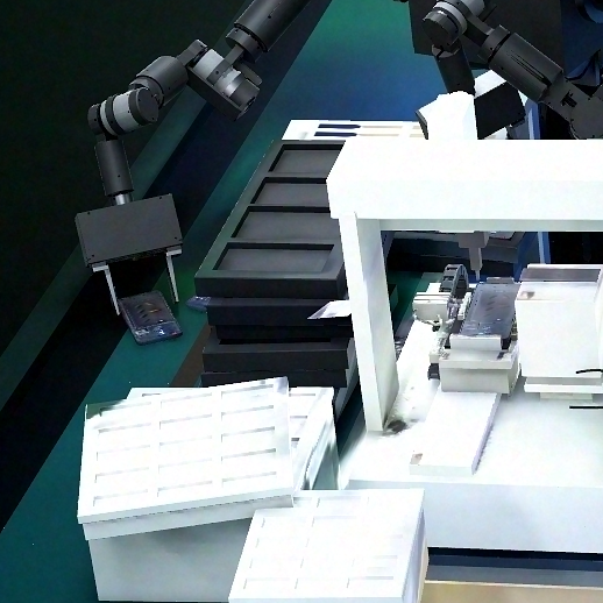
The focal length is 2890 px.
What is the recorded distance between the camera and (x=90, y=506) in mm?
3745

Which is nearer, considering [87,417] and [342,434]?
[87,417]

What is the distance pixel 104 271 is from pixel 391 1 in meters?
1.325

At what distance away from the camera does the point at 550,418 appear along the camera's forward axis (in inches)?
162.86

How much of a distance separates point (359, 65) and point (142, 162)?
0.559 m

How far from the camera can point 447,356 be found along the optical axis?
414.4cm

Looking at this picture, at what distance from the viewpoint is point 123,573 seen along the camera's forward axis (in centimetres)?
389.7

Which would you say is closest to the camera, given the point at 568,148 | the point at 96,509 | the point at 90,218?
the point at 96,509

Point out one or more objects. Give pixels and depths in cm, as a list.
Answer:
- black tray (300,316): 419.4 cm
- fixture (461,368): 417.5 cm

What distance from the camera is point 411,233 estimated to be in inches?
183.70

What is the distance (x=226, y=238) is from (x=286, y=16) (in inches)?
25.76

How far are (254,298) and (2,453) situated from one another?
0.450 meters

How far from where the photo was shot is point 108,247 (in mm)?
4600

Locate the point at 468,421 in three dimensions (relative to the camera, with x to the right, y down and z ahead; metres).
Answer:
(0.238, 0.172, 4.121)

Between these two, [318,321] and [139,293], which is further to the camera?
[139,293]

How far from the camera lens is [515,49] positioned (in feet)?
14.281

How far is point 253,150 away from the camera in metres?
5.162

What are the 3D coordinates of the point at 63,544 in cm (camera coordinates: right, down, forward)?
(-33.5, 34.1, 406.7)
